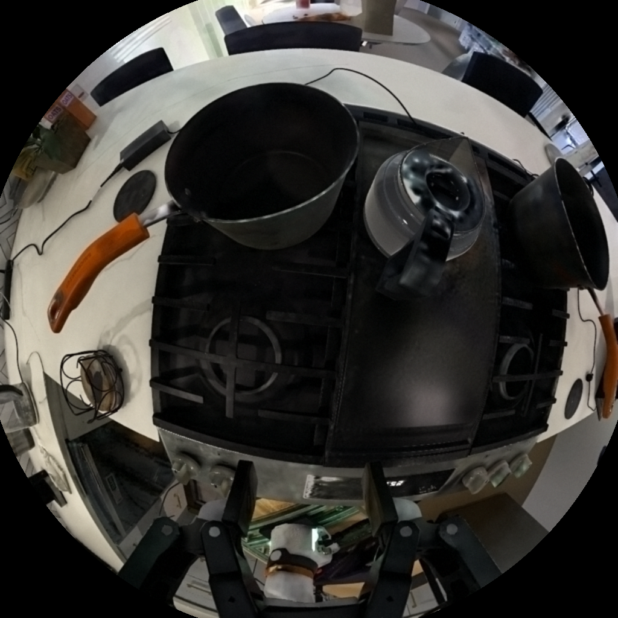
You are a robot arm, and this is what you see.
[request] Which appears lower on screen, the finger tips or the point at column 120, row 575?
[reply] The point at column 120, row 575
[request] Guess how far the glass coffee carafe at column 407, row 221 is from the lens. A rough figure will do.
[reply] 0.17 metres
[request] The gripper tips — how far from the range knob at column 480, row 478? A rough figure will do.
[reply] 0.40 metres
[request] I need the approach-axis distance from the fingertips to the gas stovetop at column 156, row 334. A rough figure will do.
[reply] 0.17 metres
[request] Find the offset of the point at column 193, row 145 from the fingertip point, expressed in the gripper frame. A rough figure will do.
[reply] Left by 0.12 metres, up by 0.23 metres and forward by 0.13 metres
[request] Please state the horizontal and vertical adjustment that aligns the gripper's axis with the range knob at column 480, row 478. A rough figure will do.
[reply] Right by 0.31 metres and down by 0.25 metres
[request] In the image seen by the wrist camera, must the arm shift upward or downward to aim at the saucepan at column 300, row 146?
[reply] Up
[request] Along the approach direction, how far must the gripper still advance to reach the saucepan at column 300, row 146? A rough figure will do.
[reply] 0.20 metres
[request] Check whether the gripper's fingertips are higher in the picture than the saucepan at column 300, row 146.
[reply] No
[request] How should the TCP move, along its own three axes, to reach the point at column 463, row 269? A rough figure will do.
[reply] Right by 0.21 metres, up by 0.10 metres and forward by 0.18 metres
